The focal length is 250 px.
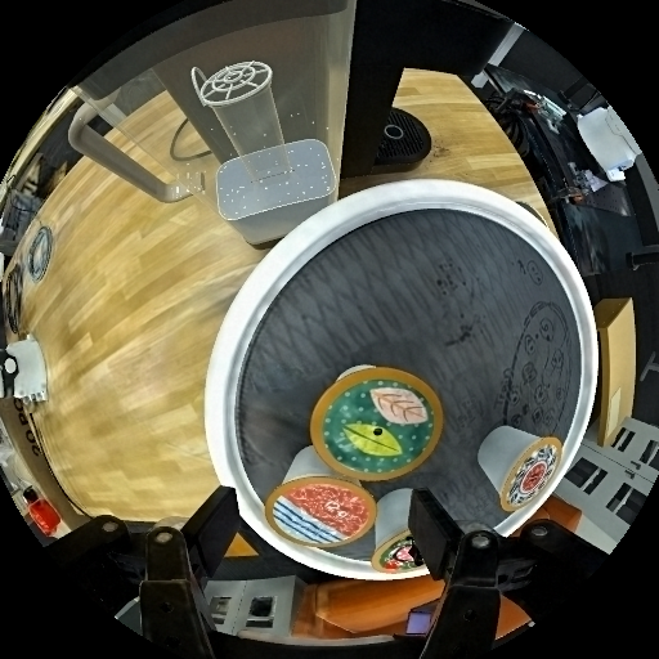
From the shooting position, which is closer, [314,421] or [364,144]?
[314,421]

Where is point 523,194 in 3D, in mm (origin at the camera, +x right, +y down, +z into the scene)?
(355, -247, 308)

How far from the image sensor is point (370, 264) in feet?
0.414

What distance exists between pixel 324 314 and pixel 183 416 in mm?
334

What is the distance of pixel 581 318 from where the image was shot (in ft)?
0.412

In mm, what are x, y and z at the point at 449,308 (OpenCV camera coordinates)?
(68, -12, 128)

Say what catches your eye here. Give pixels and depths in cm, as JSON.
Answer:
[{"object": "cup", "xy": [301, 510], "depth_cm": 8.8}, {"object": "water tank", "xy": [245, 83], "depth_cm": 6.2}]

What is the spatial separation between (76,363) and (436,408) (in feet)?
2.020

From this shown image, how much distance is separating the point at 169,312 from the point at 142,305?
0.197 feet

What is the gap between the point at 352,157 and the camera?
25.2 centimetres

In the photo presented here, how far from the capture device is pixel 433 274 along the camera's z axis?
0.415 ft

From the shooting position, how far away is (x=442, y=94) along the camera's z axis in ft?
0.965

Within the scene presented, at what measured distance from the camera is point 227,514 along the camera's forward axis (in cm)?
7.1

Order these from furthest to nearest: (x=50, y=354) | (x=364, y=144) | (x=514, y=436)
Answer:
(x=50, y=354) > (x=364, y=144) > (x=514, y=436)

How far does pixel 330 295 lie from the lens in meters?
0.127

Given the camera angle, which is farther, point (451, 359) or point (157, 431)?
point (157, 431)

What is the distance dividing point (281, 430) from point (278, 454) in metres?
0.017

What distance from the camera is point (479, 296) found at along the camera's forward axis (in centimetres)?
12.7
